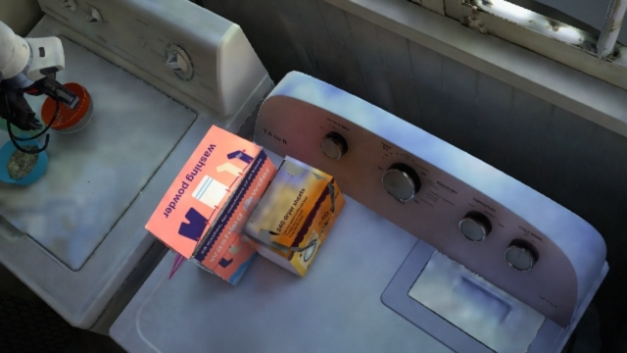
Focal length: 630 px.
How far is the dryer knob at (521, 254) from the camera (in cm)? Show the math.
Real size ≈ 5.1 cm
Opposite edges: (510, 243), (533, 266)
Size in pixels = √((533 - 510)² + (266 - 243)²) = 33 px
Distance from the camera = focal length × real size / size in pixels = 630 × 5.1 / 33 = 97.4 cm
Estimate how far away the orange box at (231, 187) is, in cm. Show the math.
Real size ≈ 23.0 cm
Opposite edges: (189, 258), (258, 145)
Size in pixels = √((258 - 189)² + (258 - 145)²) = 132 px
Distance from the camera = focal length × real size / size in pixels = 630 × 23.0 / 132 = 109.8 cm
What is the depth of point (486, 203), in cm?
103.9
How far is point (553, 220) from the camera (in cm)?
100.1
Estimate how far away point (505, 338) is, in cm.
109.1
